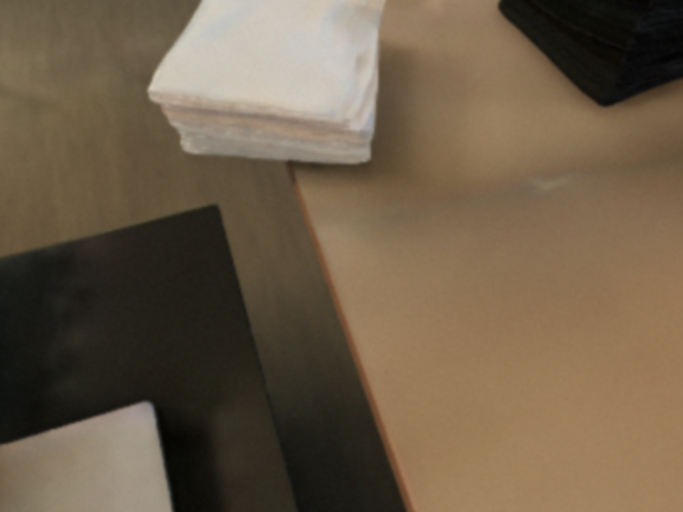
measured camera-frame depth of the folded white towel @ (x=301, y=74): 53.5 cm
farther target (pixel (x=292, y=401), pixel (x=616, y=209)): Pixel (x=292, y=401)
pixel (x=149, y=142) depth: 165.5 cm
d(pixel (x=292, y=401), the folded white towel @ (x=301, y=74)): 86.3 cm
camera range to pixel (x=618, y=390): 51.6 cm
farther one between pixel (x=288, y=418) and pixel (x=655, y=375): Pixel (x=288, y=418)
